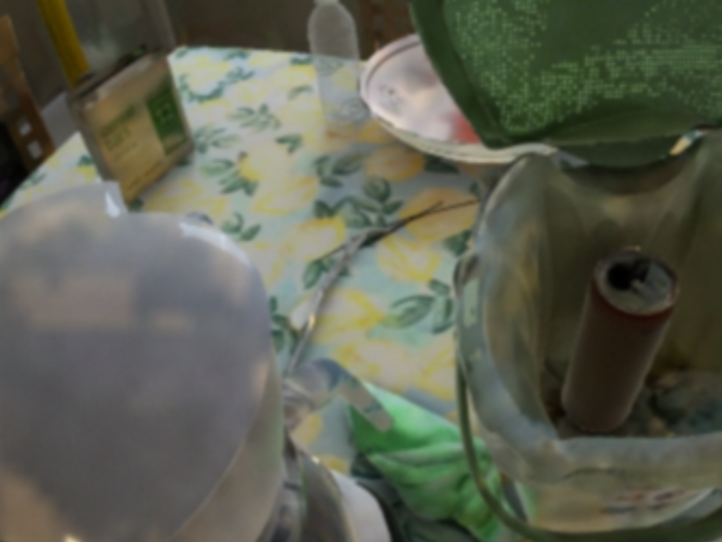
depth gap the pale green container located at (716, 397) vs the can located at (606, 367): 2.8 inches.
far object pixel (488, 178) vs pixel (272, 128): Pixel (272, 128).
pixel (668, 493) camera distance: 11.9 inches.
